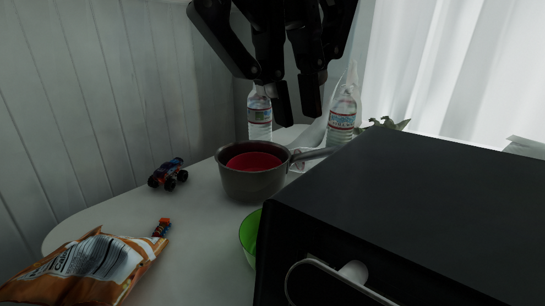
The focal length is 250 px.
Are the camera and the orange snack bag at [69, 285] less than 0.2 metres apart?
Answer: Nope.
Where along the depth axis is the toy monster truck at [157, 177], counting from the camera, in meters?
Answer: 0.524
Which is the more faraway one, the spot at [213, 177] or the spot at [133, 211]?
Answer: spot at [213, 177]
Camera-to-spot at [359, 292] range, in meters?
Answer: 0.093
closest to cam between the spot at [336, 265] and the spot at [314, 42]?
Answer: spot at [336, 265]
